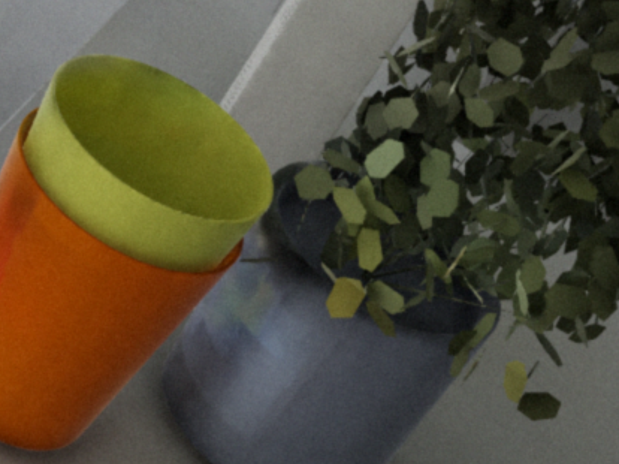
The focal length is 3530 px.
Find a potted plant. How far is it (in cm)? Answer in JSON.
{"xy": [404, 294], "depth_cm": 114.2}
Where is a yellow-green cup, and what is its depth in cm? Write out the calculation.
Pixel: (133, 153)
Opposite edges: (42, 100), (252, 227)
Size in pixels = sqrt((252 - 42)**2 + (227 - 100)**2) = 245 px
Physical size ~ 7.3 cm
Distance from the camera = focal length * physical size / size in pixels = 3530 * 7.3 / 245 = 105.2 cm
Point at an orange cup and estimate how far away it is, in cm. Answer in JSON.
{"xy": [42, 325], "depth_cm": 106.4}
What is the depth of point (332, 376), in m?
1.109
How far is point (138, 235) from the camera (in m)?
1.042
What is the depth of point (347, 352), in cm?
110.4
